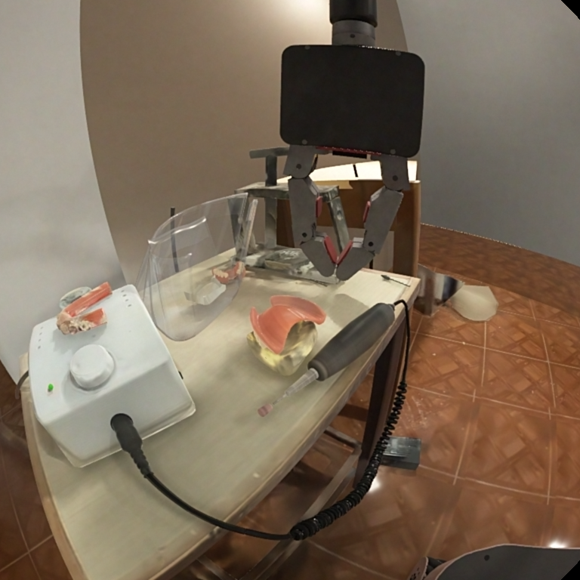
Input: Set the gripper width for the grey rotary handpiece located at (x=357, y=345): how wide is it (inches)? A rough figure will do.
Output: 1
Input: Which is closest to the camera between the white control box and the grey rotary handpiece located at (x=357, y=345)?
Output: white control box
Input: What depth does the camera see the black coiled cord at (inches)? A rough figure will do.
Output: 6
